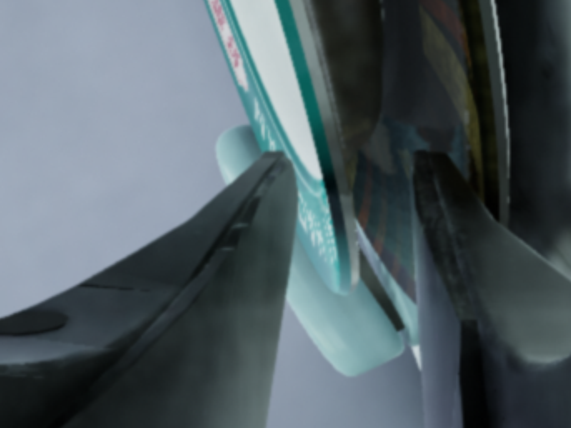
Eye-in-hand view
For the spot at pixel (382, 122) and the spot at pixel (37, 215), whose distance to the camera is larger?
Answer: The spot at pixel (37, 215) is the more distant one.
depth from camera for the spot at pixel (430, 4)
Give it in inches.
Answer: The camera is 5.4 inches from the spot at pixel (430, 4).
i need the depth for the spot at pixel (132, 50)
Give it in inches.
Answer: It's 16.7 inches away.
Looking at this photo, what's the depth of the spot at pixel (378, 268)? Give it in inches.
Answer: Somewhere near 12.1 inches.
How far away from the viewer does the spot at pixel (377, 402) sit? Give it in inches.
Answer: I'd estimate 16.8 inches.
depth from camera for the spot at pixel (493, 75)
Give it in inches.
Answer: The spot at pixel (493, 75) sits about 4.1 inches away.
